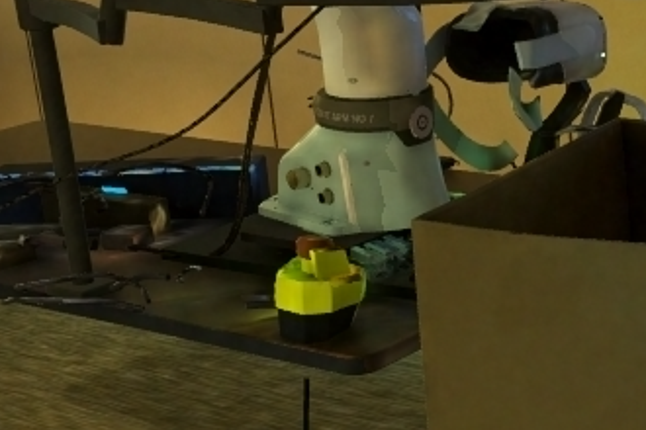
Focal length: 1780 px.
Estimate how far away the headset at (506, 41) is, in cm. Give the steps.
Real span ~ 16.3 cm
Edges: (456, 16), (581, 80)
Span in pixels = sqrt((581 - 456)**2 + (80 - 16)**2) = 140 px
Depth = focal length * real span / span in pixels = 1780 * 16.3 / 140 = 207.2 cm
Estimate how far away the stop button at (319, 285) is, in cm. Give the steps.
Real span ~ 9.7 cm
Edges: (298, 342), (334, 247)
Span in pixels = sqrt((334 - 298)**2 + (342 - 247)**2) = 102 px
Depth = focal length * real span / span in pixels = 1780 * 9.7 / 102 = 169.3 cm
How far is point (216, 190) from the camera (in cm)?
213.2
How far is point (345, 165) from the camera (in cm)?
188.0
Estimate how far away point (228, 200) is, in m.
2.136
